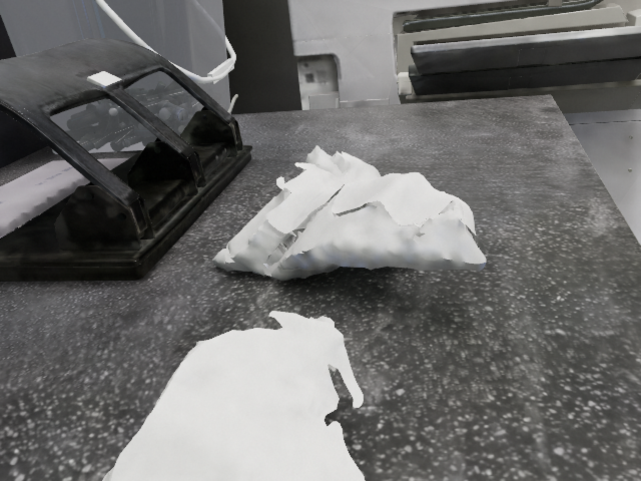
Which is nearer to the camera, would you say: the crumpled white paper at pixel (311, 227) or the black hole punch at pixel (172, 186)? crumpled white paper
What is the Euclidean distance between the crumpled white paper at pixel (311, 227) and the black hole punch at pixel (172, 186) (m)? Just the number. 0.177
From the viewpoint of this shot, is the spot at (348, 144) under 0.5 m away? No
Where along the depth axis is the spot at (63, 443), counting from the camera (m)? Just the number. 0.263
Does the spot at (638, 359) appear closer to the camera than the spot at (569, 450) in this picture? No
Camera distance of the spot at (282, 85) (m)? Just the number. 1.808
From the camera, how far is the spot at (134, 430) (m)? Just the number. 0.266
